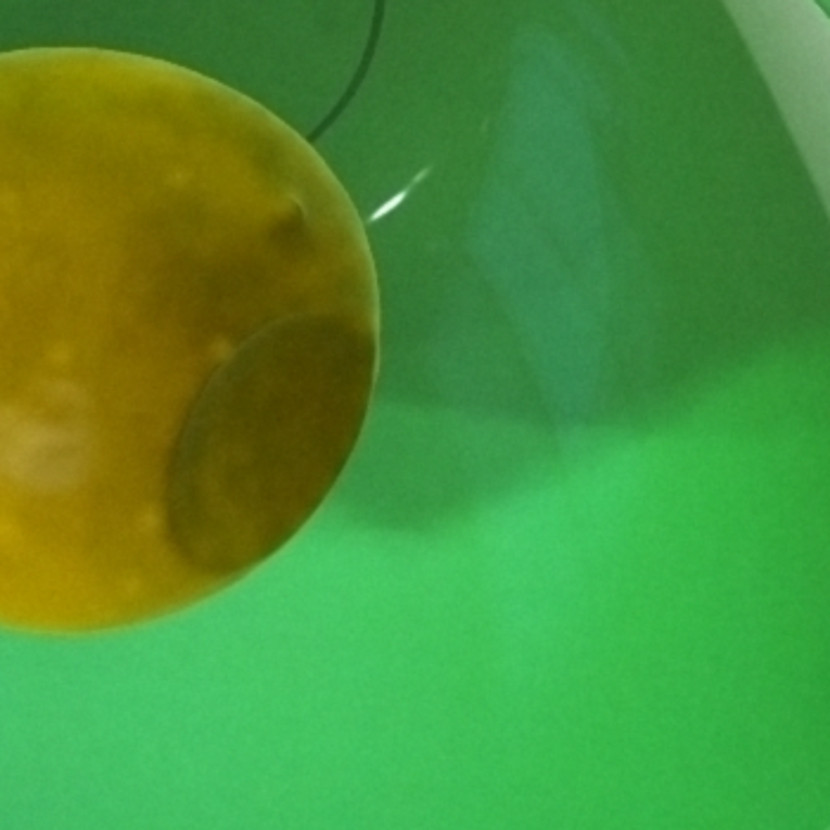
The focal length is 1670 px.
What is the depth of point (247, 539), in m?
0.167
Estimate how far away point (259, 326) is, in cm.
15.0
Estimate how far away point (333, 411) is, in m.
0.170
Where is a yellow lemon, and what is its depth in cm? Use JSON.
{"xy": [100, 385], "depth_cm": 14.5}
